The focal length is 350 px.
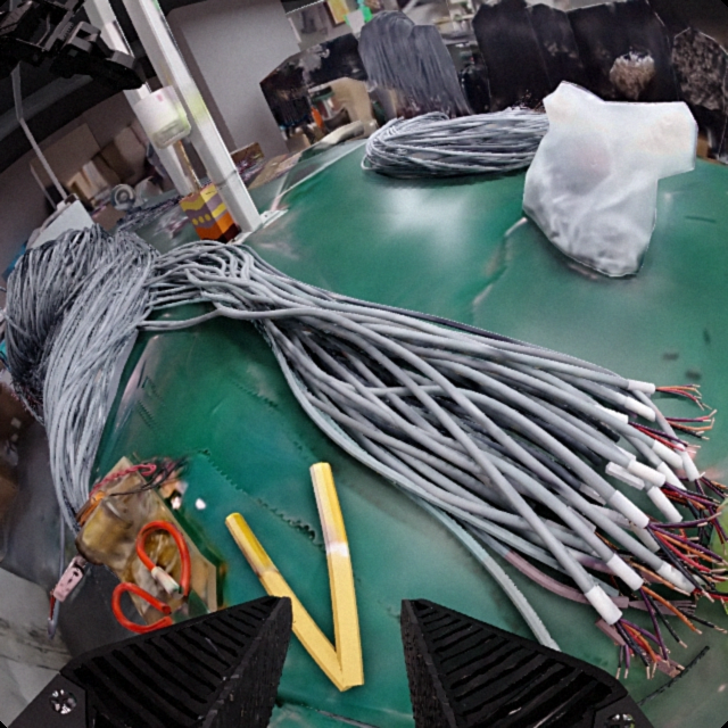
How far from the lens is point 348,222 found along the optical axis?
0.523m

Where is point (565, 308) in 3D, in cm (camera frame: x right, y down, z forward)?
(18.1, -4.9, 27.7)

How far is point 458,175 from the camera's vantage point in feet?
1.682

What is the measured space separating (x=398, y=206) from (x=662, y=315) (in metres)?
0.406

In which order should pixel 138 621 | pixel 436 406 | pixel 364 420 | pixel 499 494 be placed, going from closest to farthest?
1. pixel 499 494
2. pixel 436 406
3. pixel 364 420
4. pixel 138 621

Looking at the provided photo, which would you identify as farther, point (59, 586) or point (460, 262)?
point (460, 262)

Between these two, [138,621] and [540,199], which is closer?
[540,199]

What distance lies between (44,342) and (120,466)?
1.556ft

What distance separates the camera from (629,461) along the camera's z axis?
0.509 ft

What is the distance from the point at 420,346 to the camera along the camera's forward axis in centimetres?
25.7

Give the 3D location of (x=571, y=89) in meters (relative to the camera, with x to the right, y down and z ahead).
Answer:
(0.223, -0.295, 0.248)

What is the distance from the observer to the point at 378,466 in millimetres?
219

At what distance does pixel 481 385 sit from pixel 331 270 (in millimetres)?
274

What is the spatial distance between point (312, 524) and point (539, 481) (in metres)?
0.150

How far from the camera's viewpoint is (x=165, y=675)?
3.4 cm

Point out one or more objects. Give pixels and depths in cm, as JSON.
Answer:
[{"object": "piled grey cables", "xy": [44, 298], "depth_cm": 44.6}, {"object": "white upright posts", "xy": [150, 35], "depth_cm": 32.8}, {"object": "mauve cable", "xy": [582, 598], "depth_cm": 13.1}, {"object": "white bag", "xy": [588, 160], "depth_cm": 27.1}]

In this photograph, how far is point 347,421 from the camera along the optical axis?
0.818 feet

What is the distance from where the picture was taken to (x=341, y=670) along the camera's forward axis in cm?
13.8
